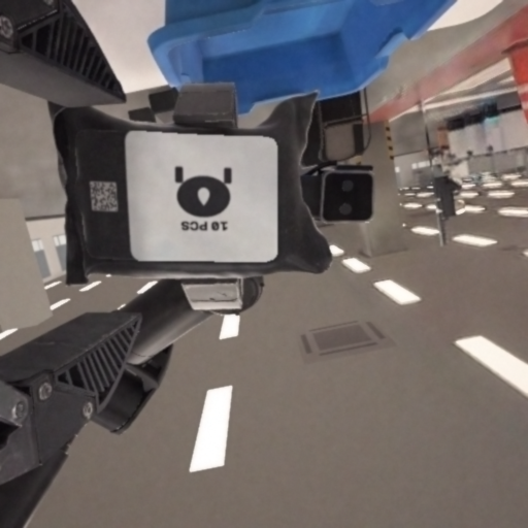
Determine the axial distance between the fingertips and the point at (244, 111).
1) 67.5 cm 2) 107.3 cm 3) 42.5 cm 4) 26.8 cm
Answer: 3) 42.5 cm
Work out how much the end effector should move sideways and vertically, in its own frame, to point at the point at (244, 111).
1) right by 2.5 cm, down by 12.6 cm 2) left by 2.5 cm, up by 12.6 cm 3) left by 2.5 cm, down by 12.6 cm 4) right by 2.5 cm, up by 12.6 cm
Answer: 2) left by 2.5 cm, up by 12.6 cm
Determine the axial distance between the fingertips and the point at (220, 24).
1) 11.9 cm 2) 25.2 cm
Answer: 1) 11.9 cm
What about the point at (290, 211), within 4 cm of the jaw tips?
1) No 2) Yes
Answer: 1) No
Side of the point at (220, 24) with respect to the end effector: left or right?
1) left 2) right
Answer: 2) right
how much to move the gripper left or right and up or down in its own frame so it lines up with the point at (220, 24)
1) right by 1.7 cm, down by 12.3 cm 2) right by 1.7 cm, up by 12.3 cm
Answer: 2) right by 1.7 cm, up by 12.3 cm
